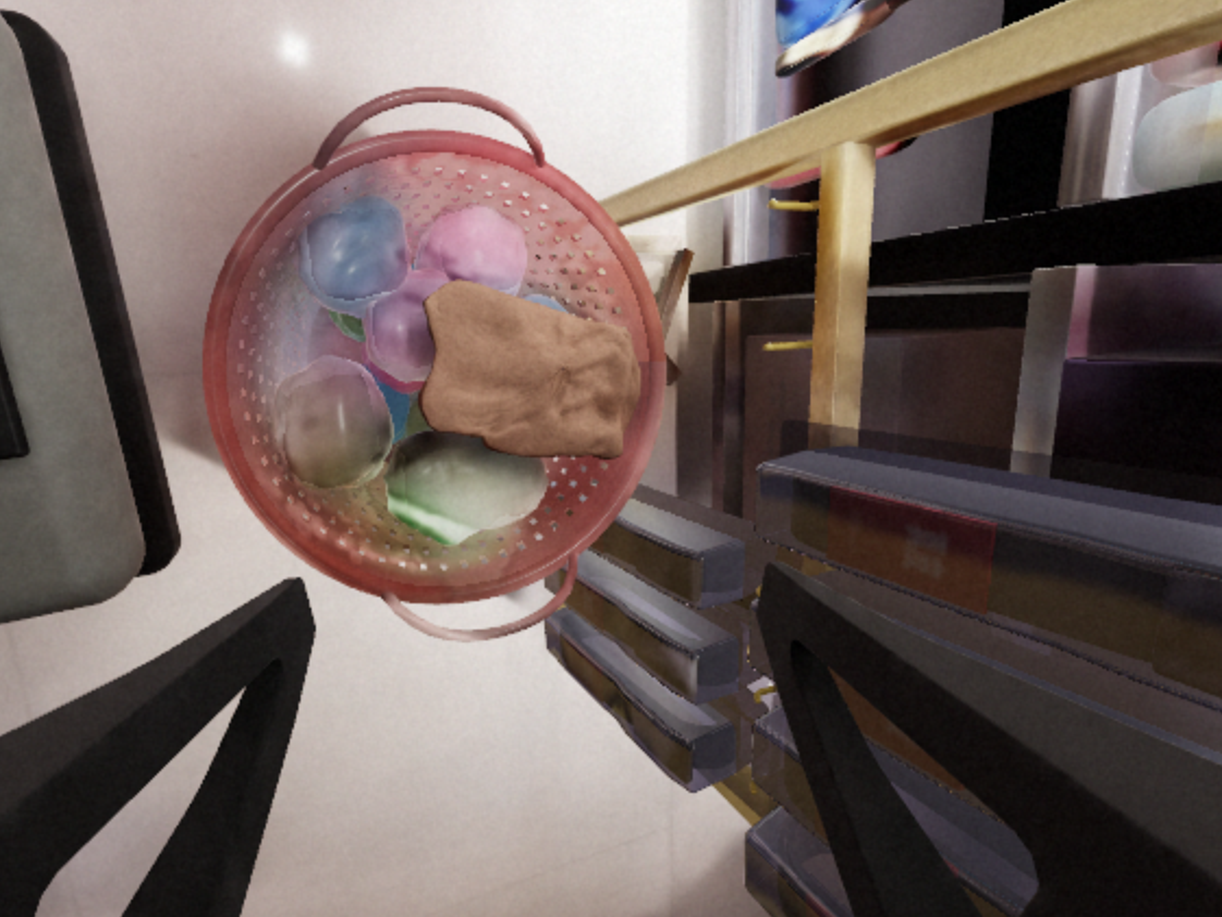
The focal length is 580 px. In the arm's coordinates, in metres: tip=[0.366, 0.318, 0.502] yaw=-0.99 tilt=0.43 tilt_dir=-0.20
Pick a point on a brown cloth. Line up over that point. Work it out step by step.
Brown cloth: pixel (504, 362)
Where the gripper would land: (381, 390)
Error right in the image ≈ 0.074 m
Error up in the image ≈ 0.030 m
Image right, in the arm's axes = (cos(yaw), sin(yaw)) = (cos(-0.99), sin(-0.99)) = (0.549, -0.836)
Image up, in the arm's axes = (-sin(yaw), cos(yaw)) = (0.836, 0.549)
Move = error right × image right + error up × image up = 0.074 × (0.549, -0.836) + 0.030 × (0.836, 0.549) = (0.066, -0.045) m
Goal = tip + move = (0.366, 0.318) + (0.066, -0.045) = (0.432, 0.273) m
Distance to move = √(0.066² + (-0.045)²) = 0.080 m
Lined up already (within 0.02 m)? 0.080 ≥ 0.02, so no
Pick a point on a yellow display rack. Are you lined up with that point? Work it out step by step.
Yellow display rack: pixel (1079, 33)
Where the gripper would land: (381, 390)
Error right in the image ≈ 0.253 m
Error up in the image ≈ 0.162 m
Image right, in the arm's axes = (cos(yaw), sin(yaw)) = (cos(-0.99), sin(-0.99)) = (0.549, -0.836)
Image up, in the arm's axes = (-sin(yaw), cos(yaw)) = (0.836, 0.549)
Move = error right × image right + error up × image up = 0.253 × (0.549, -0.836) + 0.162 × (0.836, 0.549) = (0.274, -0.123) m
Goal = tip + move = (0.366, 0.318) + (0.274, -0.123) = (0.640, 0.195) m
Distance to move = √(0.274² + (-0.123)²) = 0.300 m
Lined up (within 0.02 m)? 0.300 ≥ 0.02, so no
